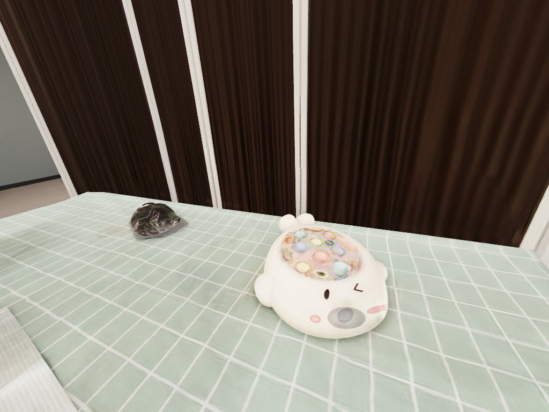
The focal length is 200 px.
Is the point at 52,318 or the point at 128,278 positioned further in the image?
the point at 128,278

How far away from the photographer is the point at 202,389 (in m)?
0.218

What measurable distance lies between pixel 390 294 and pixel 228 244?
33.2 centimetres

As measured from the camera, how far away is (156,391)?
219 millimetres

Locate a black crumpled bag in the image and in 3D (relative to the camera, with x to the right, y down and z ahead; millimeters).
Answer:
(169, 222), at (-273, 44, 532)

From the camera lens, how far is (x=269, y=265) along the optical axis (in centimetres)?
33.6

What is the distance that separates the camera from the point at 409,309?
296mm

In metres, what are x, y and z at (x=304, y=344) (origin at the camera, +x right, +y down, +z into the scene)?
(0.038, 0.172, 0.255)

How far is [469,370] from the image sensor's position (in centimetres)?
22.3

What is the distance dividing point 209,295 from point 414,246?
0.403m

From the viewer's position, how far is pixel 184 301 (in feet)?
1.077

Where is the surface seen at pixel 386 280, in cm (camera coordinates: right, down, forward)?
(19.1, 12.8, 34.9)

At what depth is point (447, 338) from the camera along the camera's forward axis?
0.255 meters

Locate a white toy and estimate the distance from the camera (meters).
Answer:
(341, 300), 0.264 meters

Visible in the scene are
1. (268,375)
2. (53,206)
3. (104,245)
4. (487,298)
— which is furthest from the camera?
(53,206)

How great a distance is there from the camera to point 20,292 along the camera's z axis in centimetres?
36.4

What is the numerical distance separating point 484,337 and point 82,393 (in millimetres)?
472

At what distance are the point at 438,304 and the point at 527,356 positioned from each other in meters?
0.086

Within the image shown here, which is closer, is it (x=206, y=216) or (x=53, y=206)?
(x=206, y=216)
